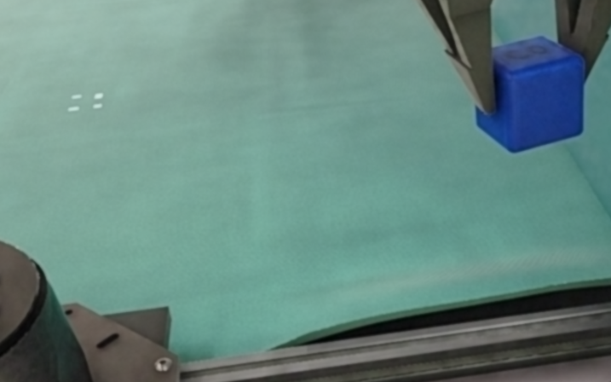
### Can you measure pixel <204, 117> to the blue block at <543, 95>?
42.9 cm

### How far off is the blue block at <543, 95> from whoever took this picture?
40.8 cm

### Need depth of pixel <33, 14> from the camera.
110.7 cm

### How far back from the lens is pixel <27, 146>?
77.7 cm

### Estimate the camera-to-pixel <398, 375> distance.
46.3 cm

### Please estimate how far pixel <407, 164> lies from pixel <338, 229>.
9.8 cm

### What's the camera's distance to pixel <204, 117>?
79.1 cm

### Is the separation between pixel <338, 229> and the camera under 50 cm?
no

